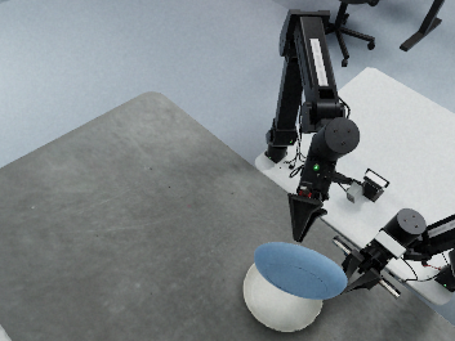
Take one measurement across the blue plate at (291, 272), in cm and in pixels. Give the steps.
True size ≈ 18.9 cm
Edge pixels: (254, 256), (346, 286)
Apparent size = √((346 − 254)² + (286 − 256)²) = 97 px
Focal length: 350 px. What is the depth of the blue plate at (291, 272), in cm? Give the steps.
Distance = focal length × true size / apparent size = 350 × 18.9 / 97 = 68.2 cm
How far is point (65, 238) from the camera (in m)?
0.910
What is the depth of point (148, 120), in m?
1.157
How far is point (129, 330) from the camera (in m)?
0.806
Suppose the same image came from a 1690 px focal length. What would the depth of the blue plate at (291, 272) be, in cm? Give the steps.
Distance = focal length × true size / apparent size = 1690 × 18.9 / 97 = 329.3 cm
